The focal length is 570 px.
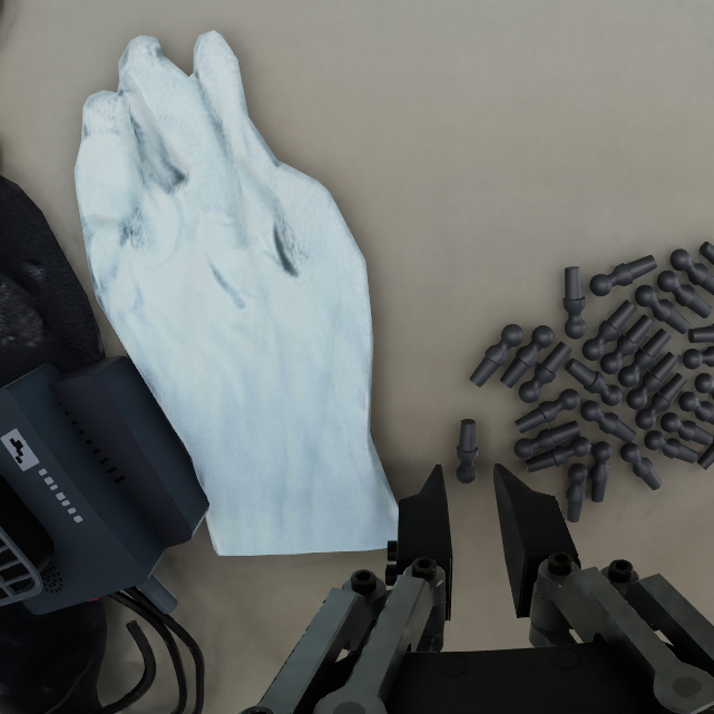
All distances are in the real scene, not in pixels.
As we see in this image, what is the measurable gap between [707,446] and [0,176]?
0.28 m

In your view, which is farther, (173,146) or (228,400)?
(228,400)

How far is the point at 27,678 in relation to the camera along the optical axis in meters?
0.19

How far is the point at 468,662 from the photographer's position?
0.09m

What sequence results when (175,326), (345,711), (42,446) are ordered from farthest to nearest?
(175,326) > (42,446) > (345,711)

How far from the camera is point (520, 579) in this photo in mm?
125

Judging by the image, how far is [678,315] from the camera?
16.4cm

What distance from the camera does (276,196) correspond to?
16.5cm

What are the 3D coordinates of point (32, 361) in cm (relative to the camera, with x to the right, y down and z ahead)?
(-11.5, 0.4, 18.1)

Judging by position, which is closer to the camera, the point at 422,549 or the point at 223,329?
the point at 422,549

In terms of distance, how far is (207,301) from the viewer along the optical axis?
0.17 metres

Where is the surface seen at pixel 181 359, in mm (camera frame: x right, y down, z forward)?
(-58, 1, 184)

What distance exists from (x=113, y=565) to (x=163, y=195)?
4.71 inches

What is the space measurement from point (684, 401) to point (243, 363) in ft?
0.48

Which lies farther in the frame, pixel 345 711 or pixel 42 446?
pixel 42 446

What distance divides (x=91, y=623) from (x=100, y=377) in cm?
11.4

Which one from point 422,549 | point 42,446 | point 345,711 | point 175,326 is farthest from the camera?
point 175,326

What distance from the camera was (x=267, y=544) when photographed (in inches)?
7.73

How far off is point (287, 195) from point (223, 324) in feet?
0.15

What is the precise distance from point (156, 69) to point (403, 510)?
0.489 feet

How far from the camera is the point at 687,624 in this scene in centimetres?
8.2

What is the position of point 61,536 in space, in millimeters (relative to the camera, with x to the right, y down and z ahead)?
(-99, 61, 169)

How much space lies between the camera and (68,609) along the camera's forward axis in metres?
0.20
